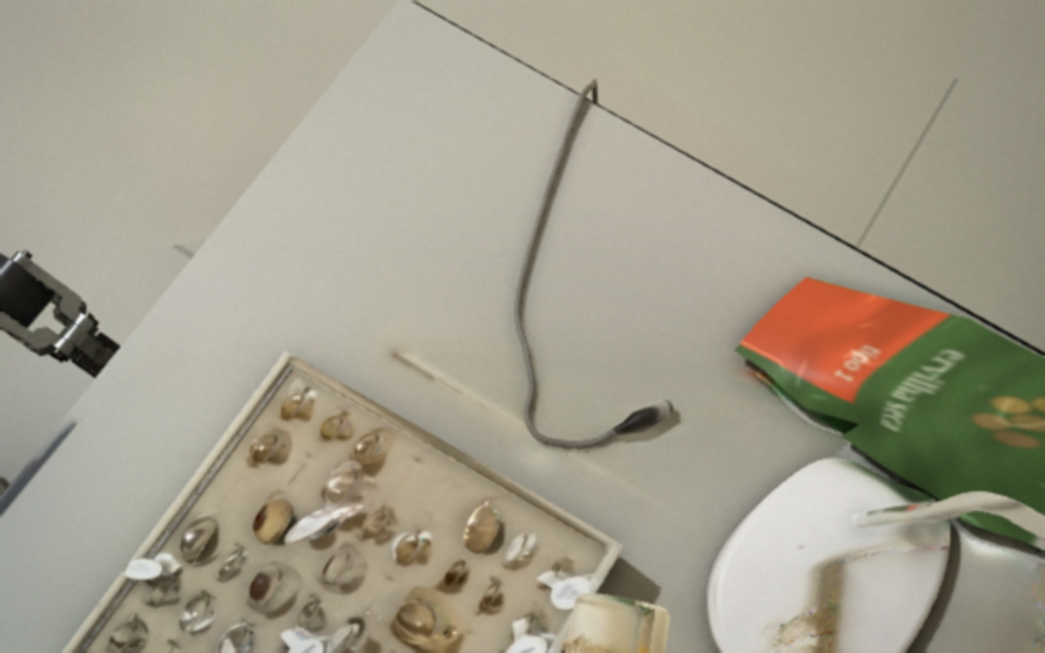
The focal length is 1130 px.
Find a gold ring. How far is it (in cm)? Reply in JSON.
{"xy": [480, 531], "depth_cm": 52.6}
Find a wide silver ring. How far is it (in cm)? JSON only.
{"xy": [206, 529], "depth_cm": 52.8}
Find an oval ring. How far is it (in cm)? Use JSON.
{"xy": [271, 515], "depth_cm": 52.8}
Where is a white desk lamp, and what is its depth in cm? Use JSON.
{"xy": [861, 552], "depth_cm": 54.4}
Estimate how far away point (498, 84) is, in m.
0.646
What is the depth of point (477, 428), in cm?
57.9
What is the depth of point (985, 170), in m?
1.455
